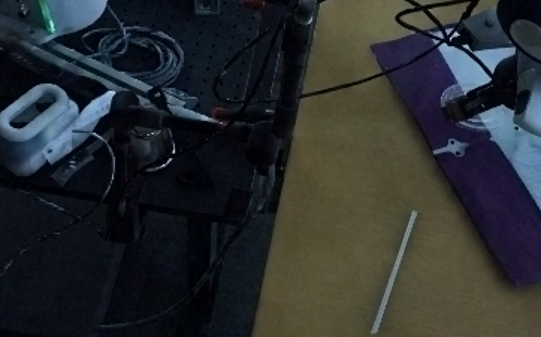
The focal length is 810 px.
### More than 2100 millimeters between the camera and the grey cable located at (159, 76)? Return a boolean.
false

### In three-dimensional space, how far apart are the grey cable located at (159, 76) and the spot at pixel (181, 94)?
43 millimeters

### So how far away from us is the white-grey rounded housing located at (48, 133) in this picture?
1069 millimeters

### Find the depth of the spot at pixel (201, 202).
1103 millimeters

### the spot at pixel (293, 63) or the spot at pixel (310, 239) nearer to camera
the spot at pixel (293, 63)

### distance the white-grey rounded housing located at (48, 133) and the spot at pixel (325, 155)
388 millimeters

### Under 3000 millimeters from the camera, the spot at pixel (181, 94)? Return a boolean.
true

